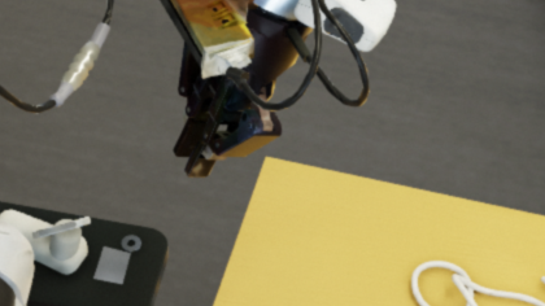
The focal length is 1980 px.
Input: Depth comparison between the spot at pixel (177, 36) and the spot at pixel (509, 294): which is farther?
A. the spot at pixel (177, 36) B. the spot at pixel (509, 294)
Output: A
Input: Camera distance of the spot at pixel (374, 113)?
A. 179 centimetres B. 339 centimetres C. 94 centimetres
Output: B
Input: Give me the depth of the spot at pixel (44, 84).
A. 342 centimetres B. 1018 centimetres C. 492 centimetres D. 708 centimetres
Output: A
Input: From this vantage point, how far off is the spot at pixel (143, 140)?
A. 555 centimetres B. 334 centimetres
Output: B
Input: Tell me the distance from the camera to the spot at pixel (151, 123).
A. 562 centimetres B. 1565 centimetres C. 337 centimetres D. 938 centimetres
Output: C
